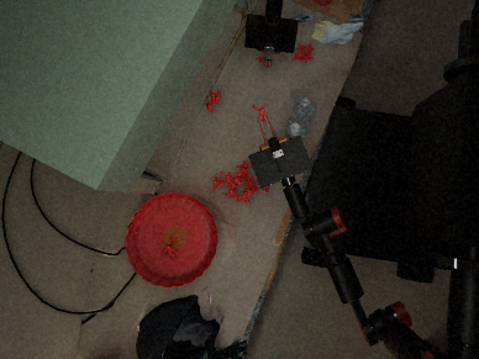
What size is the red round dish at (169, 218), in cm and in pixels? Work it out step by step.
True size ≈ 25.3 cm
Edge pixels: (137, 273), (205, 206)
Size in the image = sqrt((205 - 137)^2 + (273 - 206)^2) = 95 px
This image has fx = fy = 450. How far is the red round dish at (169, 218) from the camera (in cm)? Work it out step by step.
Depth = focal length * true size / size in the image = 450 * 25.3 / 95 = 119.8 cm
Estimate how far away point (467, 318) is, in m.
0.767
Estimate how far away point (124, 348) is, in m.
1.230
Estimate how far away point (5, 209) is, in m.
1.290
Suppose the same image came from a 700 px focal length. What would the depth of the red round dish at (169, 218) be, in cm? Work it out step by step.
Depth = focal length * true size / size in the image = 700 * 25.3 / 95 = 186.4 cm
